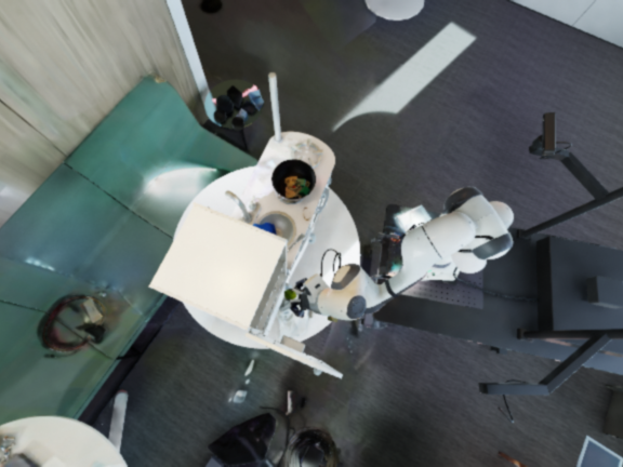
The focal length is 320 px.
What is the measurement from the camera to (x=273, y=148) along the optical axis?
137.8cm

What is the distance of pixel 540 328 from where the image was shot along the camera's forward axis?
1.559m

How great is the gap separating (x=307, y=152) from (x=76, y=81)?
4.133ft

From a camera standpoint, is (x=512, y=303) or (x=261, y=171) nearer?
(x=261, y=171)

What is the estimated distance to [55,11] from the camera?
1311 mm

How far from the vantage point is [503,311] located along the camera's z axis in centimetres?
158.7

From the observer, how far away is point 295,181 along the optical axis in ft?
4.187

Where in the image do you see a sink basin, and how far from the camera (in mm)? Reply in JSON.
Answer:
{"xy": [279, 218], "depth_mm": 1315}

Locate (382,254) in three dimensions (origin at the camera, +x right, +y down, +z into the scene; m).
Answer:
(0.343, 0.104, 1.629)

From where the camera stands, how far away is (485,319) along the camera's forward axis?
5.146 ft

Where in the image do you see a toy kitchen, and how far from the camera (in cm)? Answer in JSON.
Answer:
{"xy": [206, 247], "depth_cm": 84.3}

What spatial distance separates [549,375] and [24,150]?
7.843ft

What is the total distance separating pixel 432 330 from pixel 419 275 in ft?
2.315

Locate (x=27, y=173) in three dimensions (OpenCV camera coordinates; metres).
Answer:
(-1.471, -0.310, 1.557)

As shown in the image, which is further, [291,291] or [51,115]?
[51,115]

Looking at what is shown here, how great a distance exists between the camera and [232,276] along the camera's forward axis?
0.824 m

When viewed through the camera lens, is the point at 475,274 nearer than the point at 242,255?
No

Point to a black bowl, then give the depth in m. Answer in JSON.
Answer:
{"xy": [305, 172], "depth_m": 1.299}

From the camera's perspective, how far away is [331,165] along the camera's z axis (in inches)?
54.01

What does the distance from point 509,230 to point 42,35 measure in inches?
92.88
